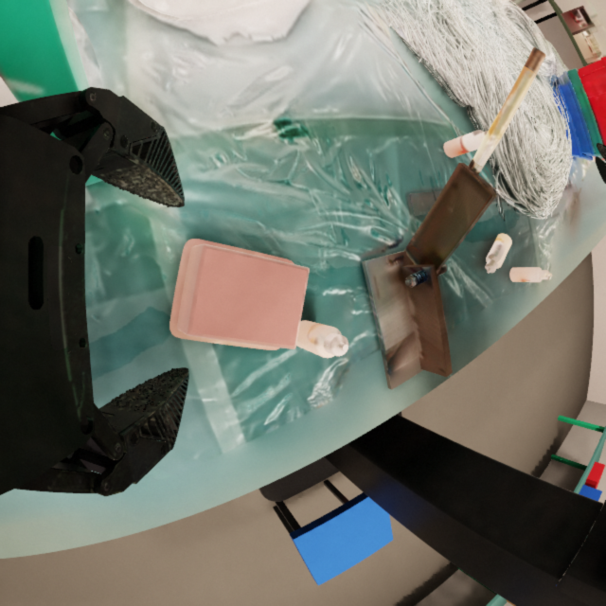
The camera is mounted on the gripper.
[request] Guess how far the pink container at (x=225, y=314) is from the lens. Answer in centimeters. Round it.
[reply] 27 centimetres
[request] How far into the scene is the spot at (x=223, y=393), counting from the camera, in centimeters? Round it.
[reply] 36 centimetres
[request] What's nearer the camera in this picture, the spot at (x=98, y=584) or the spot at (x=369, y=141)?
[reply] The spot at (x=369, y=141)
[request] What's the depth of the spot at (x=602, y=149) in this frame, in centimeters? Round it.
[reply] 39 centimetres
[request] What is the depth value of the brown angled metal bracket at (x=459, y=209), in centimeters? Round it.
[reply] 34 centimetres
